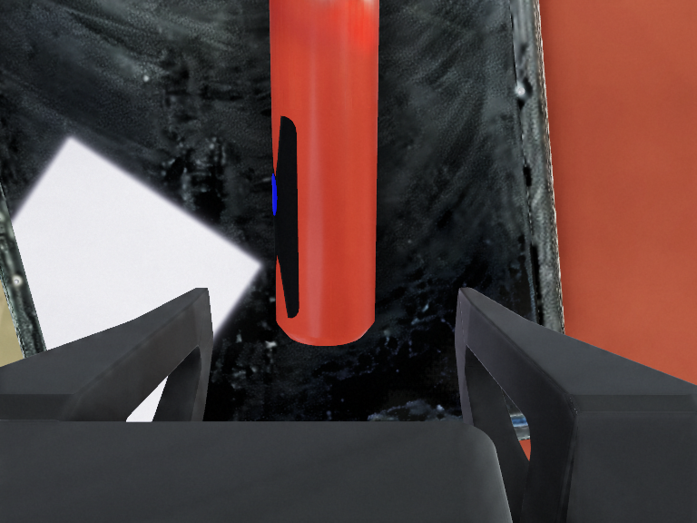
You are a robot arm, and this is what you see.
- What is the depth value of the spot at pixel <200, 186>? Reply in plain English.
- The distance from the camera to the spot at pixel <200, 186> is 23.5 centimeters.
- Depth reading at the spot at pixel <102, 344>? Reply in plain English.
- The range from the camera to the spot at pixel <102, 344> is 12.1 centimeters.
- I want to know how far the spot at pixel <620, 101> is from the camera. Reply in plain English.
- Measured from the camera, the spot at pixel <620, 101> is 23.7 centimeters away.
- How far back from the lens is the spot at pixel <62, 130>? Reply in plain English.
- The distance between the lens and the spot at pixel <62, 130> is 23.1 centimeters.
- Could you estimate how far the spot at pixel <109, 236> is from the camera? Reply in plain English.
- Measured from the camera, the spot at pixel <109, 236> is 24.0 centimeters away.
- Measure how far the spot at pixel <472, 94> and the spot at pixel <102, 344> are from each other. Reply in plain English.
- distance from the spot at pixel <472, 94> to the spot at pixel <102, 344> is roughly 14.3 centimeters
